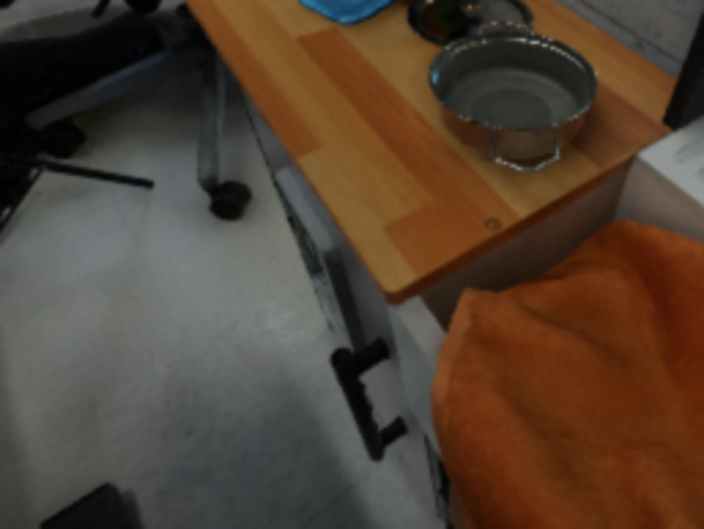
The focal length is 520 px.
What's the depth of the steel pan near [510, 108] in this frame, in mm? 299
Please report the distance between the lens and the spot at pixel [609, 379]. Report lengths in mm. 235
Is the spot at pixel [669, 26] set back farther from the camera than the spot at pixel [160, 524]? No
